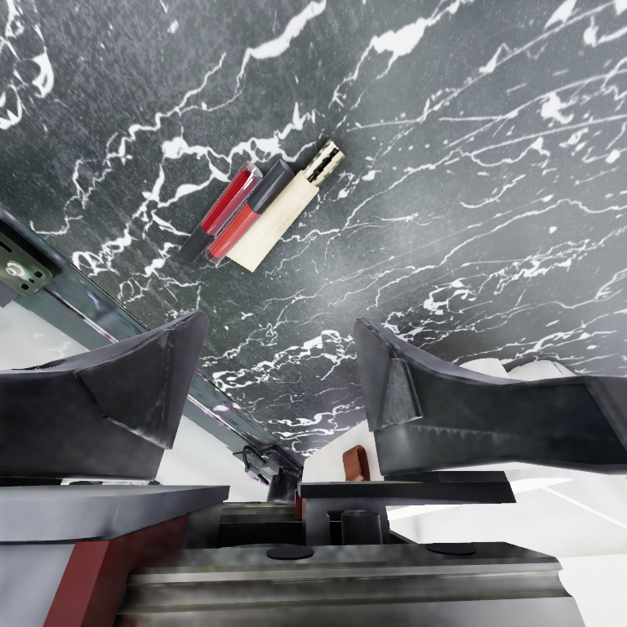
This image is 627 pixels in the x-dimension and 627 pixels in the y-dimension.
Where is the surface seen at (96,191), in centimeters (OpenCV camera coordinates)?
(-18.6, -10.5, 21.3)

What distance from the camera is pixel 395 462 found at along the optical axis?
95mm

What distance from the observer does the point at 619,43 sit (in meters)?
0.132

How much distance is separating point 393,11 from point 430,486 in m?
0.222

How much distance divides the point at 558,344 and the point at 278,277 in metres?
0.297

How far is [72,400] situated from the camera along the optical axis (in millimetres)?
61

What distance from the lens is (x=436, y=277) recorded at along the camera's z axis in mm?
227

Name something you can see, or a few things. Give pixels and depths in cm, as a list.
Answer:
- dark red lip gloss tube (240, 182): 18.1 cm
- orange red lip gloss tube (233, 235): 20.7 cm
- beige makeup tube (251, 249): 21.8 cm

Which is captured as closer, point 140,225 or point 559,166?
point 559,166

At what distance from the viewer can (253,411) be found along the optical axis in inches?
16.07

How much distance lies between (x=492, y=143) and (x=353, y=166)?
0.298ft

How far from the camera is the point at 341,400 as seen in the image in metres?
0.361

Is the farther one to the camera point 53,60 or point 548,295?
point 548,295

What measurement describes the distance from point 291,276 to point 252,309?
63mm

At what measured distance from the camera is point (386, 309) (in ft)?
0.833

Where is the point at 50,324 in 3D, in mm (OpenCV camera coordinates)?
(-352, 15, 330)

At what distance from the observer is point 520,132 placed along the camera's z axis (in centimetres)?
15.9

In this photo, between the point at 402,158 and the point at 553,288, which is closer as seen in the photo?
the point at 402,158
